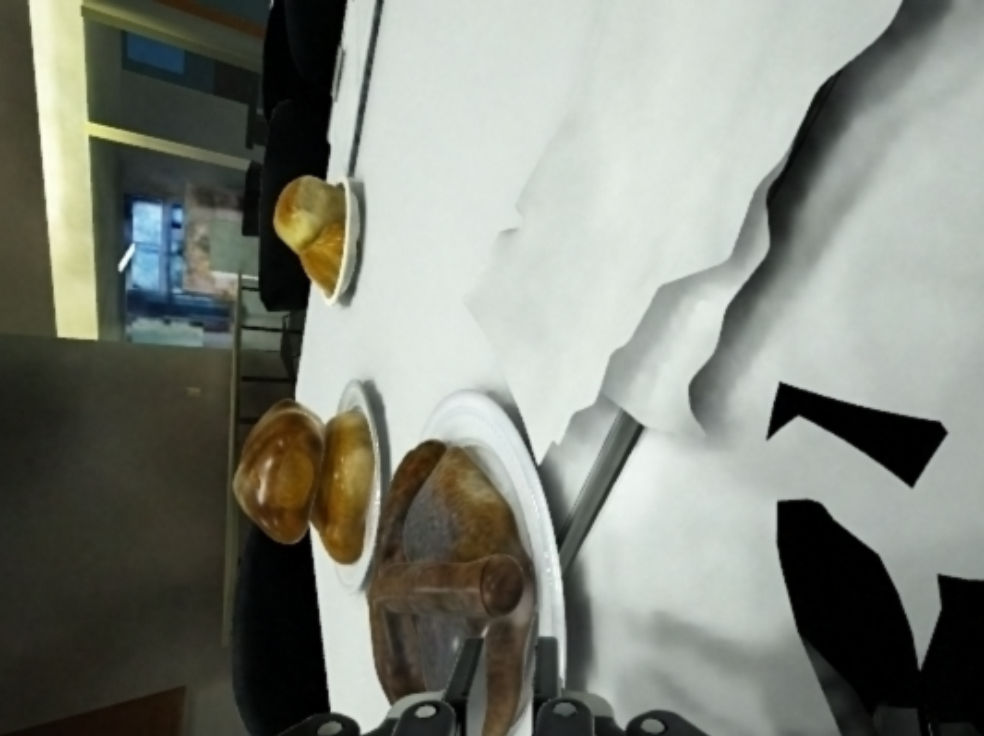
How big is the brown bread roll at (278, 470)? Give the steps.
Physical span ≈ 11.9 cm
Edge pixels: (264, 533), (295, 400)
Apparent span = sqrt((295 - 264)^2 + (533 - 400)^2) = 137 px
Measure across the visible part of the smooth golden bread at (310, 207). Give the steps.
Physical span ≈ 8.2 cm
Edge pixels: (276, 232), (338, 188)
Apparent span = sqrt((338 - 276)^2 + (232 - 188)^2) = 76 px
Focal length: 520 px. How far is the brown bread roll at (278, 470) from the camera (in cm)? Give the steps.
Depth = focal length * physical span / apparent span = 520 * 11.9 / 137 = 45.2 cm
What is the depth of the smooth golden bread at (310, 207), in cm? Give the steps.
Depth = focal length * physical span / apparent span = 520 * 8.2 / 76 = 56.1 cm
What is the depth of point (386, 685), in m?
0.232
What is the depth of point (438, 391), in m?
0.331
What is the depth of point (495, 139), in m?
0.281
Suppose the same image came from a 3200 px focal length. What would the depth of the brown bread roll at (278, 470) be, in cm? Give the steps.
Depth = focal length * physical span / apparent span = 3200 * 11.9 / 137 = 278.0 cm
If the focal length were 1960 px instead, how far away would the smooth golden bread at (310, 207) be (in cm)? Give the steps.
Depth = focal length * physical span / apparent span = 1960 * 8.2 / 76 = 211.5 cm
